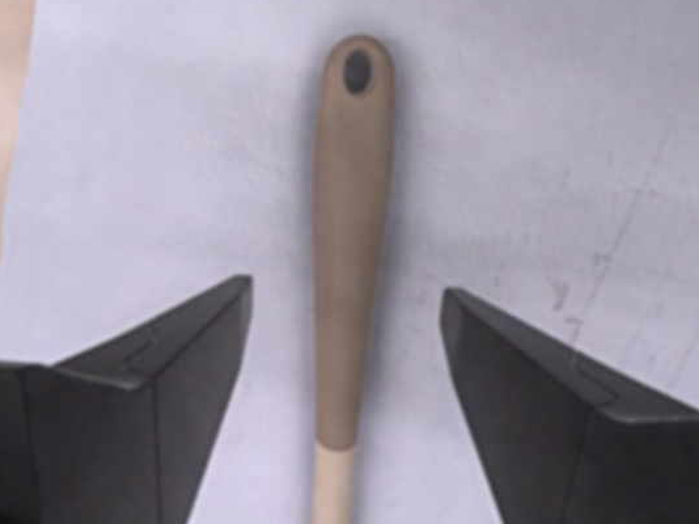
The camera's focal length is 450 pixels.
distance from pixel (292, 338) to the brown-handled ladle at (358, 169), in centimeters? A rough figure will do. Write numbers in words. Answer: seven centimetres
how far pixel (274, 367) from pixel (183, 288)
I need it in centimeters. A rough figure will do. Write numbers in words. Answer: four centimetres
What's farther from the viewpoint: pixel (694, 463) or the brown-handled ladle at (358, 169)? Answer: the brown-handled ladle at (358, 169)
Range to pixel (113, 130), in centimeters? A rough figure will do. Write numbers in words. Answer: thirteen centimetres
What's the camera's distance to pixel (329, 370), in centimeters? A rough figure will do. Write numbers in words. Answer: fifteen centimetres
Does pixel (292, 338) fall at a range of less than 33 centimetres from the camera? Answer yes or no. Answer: yes
